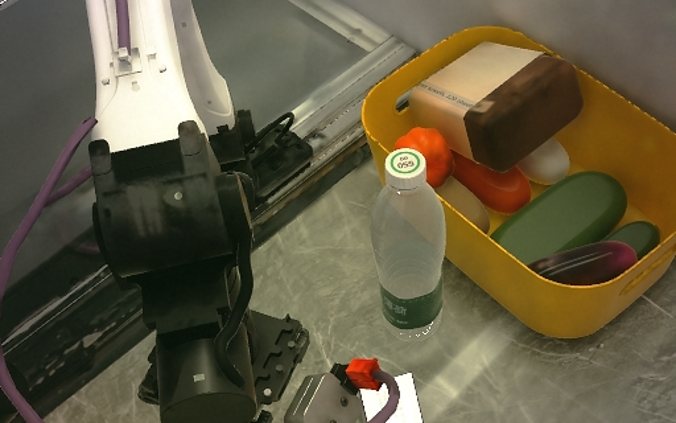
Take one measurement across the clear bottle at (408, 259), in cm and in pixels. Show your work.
True span ≈ 5.8 cm
Endpoints: (374, 259), (443, 259)
Span in pixels = 443 - 374 = 69 px
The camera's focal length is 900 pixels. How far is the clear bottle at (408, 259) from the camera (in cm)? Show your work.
Depth = focal length · true span / span in pixels = 900 · 5.8 / 69 = 75.7 cm
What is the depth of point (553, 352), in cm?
83.3
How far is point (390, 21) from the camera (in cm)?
110.1
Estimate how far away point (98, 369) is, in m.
0.884
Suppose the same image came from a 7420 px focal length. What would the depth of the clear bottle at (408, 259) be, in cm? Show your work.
Depth = focal length · true span / span in pixels = 7420 · 5.8 / 69 = 623.7 cm
